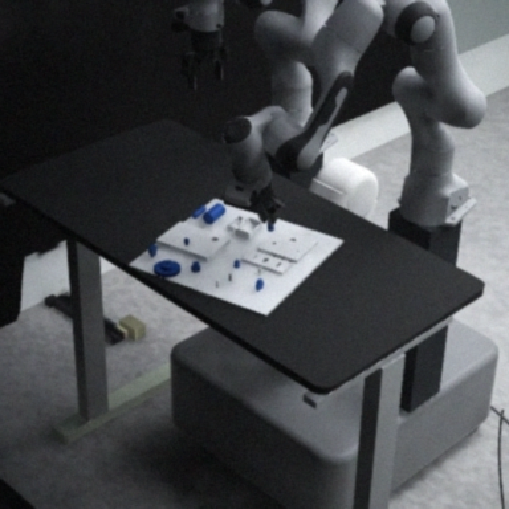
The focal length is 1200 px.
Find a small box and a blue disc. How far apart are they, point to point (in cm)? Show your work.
Small box: at (134, 332), depth: about 416.3 cm
Blue disc: at (165, 268), depth: about 283.6 cm
Gap in the image plane: about 38.1 cm
Depth gap = 416.3 - 283.6 = 132.7 cm
Distance = sqrt(gap in the image plane^2 + depth gap^2) = sqrt(38.1^2 + 132.7^2) = 138.1 cm
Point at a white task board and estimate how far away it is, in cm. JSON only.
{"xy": [284, 249], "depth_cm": 295.3}
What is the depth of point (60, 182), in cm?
319.8
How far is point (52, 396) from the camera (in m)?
3.91
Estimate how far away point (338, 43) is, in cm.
265.4
